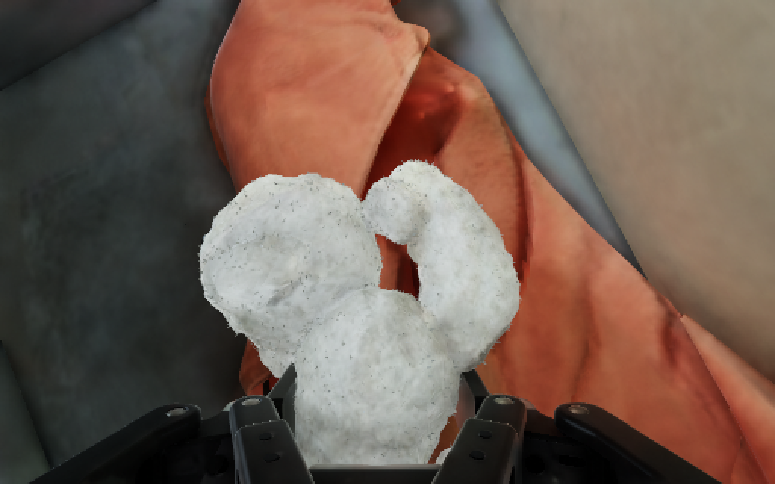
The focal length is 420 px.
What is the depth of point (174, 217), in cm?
27.8
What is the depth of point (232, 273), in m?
0.116
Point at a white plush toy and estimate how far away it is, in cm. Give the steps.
Position in the image: (335, 312)
Opposite edges: (299, 175), (446, 418)
Span in the image = √((446 − 299)² + (418 − 175)²) = 284 px
Actual span ≈ 9.1 cm
Distance from the camera = focal length × actual span ÷ span in the image = 420 × 9.1 ÷ 284 = 13.5 cm
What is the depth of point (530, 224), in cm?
23.2
